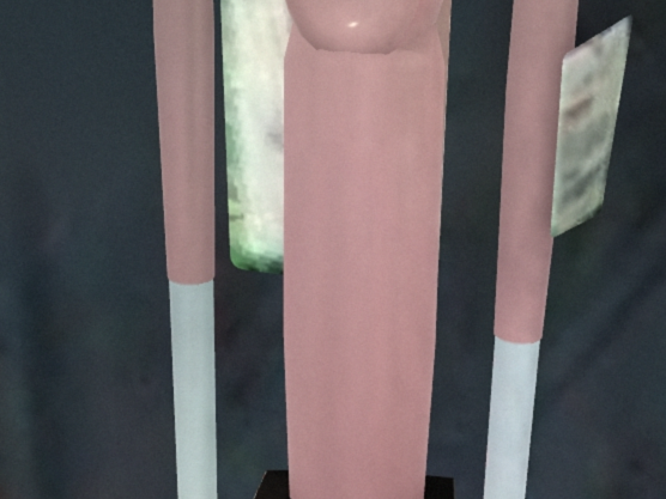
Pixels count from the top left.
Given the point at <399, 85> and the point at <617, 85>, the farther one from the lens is the point at <617, 85>.
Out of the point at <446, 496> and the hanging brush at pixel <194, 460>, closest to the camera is the point at <446, 496>.
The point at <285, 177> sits 0.129 meters from the camera.
